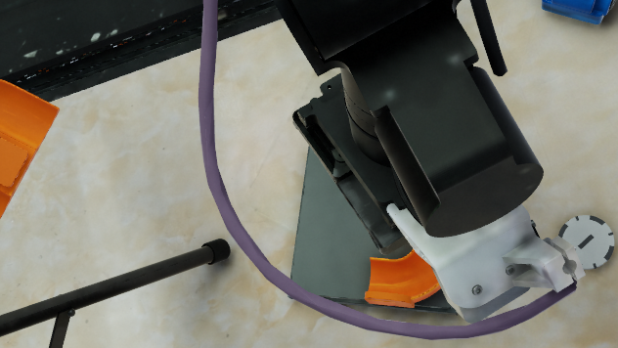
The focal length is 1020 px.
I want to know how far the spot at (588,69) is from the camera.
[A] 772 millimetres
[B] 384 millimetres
A

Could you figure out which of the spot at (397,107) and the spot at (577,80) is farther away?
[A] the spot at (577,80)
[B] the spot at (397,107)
A

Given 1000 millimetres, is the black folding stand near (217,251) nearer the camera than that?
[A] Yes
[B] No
A

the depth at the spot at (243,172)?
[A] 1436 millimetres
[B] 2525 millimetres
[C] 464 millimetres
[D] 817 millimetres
D

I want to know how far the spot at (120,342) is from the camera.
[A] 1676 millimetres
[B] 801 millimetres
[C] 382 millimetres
B

